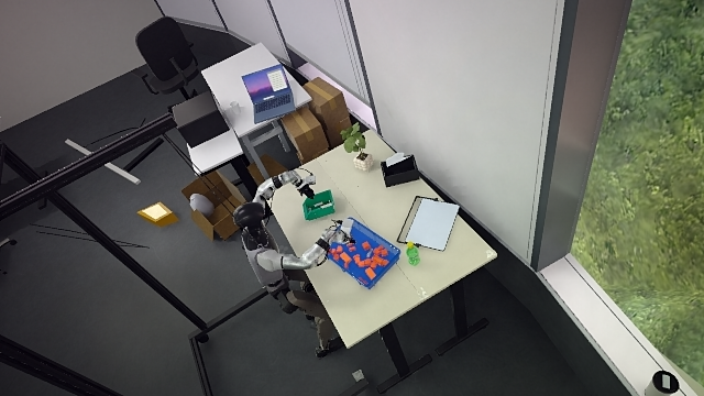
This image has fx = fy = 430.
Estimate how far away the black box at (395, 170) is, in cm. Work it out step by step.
True size ~ 20.8 cm
Edge pixels: (382, 174), (416, 166)
Apparent size = sqrt((416 - 382)**2 + (174 - 166)**2) = 35 px
Depth = focal length * true size / apparent size = 430 * 20.8 / 35 = 255.5 cm
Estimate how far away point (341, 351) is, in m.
2.697
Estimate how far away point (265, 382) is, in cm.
268.4
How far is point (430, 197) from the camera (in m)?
2.325
